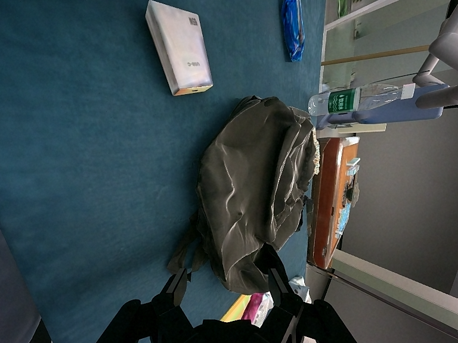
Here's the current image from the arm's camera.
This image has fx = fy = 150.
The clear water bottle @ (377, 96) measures 6.3 centimeters across.
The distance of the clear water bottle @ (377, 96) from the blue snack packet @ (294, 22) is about 27.4 centimeters.
